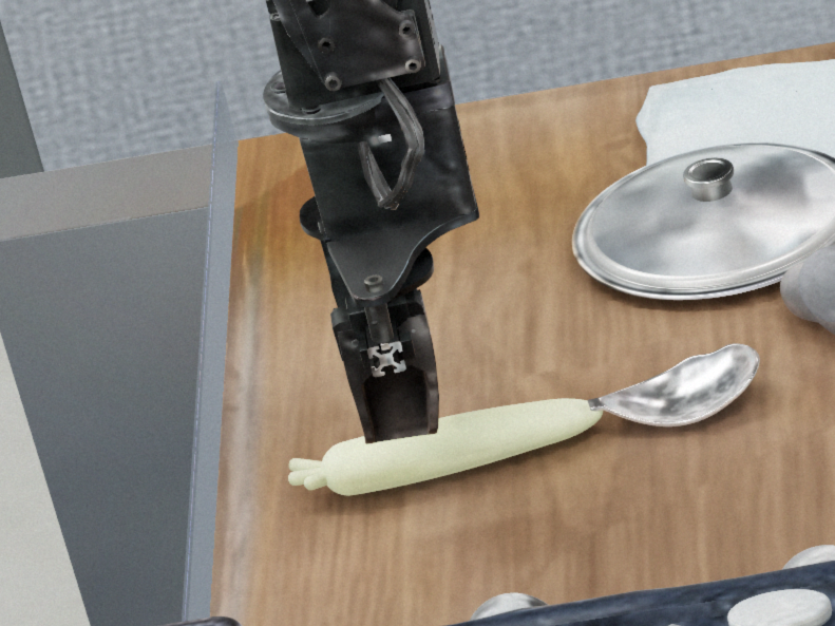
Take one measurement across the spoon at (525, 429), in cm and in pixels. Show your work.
Real size ≈ 14.5 cm
Opposite edges: (305, 485), (756, 372)
Apparent size = √((756 - 305)² + (485 - 372)²) = 465 px
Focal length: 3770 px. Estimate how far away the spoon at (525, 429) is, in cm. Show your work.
Distance from the camera = focal length · real size / apparent size = 3770 · 14.5 / 465 = 117.6 cm
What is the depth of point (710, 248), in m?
1.237
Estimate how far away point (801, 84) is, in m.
1.332
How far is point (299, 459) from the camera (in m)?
1.181
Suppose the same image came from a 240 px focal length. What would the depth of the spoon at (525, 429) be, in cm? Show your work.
Distance from the camera = focal length · real size / apparent size = 240 · 14.5 / 465 = 7.5 cm
